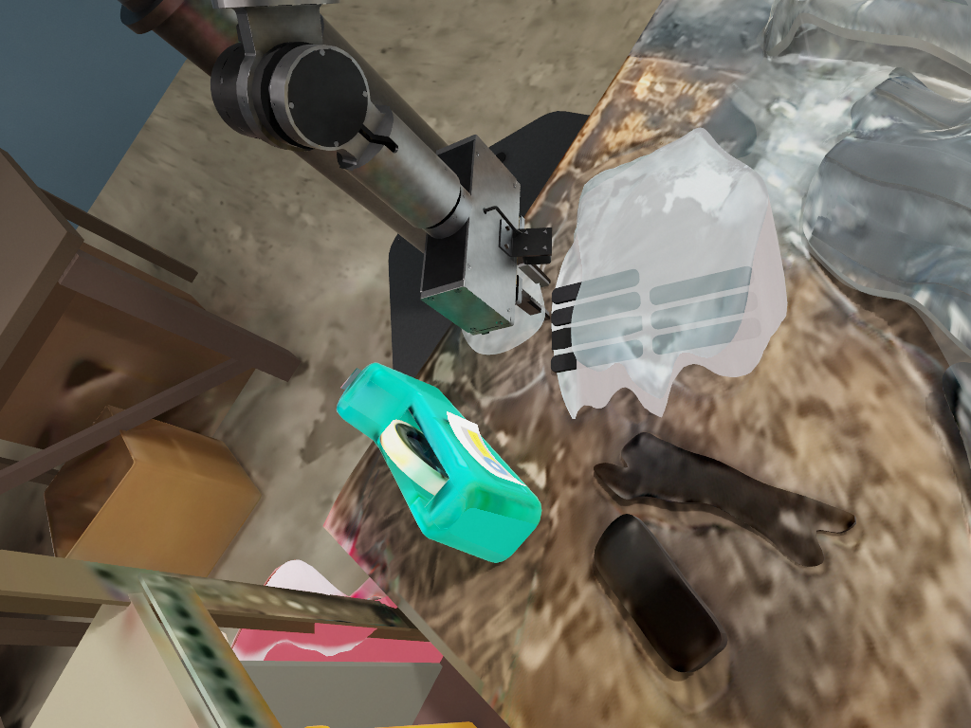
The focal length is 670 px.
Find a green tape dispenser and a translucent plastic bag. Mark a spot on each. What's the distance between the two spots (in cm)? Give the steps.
Green tape dispenser: pixel (447, 449), depth ≈ 53.6 cm
Translucent plastic bag: pixel (637, 248), depth ≈ 58.9 cm
Gap across the image ≈ 23.8 cm
Depth gap = 58.9 − 53.6 = 5.3 cm
Total distance = √(gap across the image² + depth gap²) = √(23.8² + 5.3²) = 24.4 cm
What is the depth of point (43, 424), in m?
1.894
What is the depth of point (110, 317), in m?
1.896
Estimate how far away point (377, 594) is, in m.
0.653
